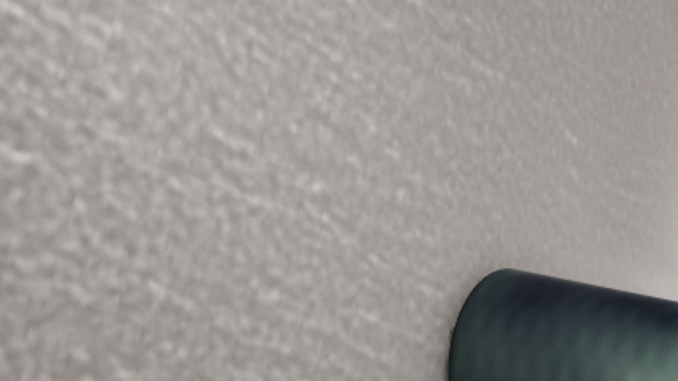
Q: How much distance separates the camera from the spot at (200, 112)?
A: Estimated at 13.0 in.
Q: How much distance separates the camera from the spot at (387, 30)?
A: Estimated at 15.2 in.
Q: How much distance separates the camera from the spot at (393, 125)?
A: Estimated at 15.4 in.
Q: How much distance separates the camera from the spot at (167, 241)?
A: Estimated at 12.7 in.
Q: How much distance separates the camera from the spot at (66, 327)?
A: Estimated at 11.8 in.
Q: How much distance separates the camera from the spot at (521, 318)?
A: Estimated at 16.2 in.
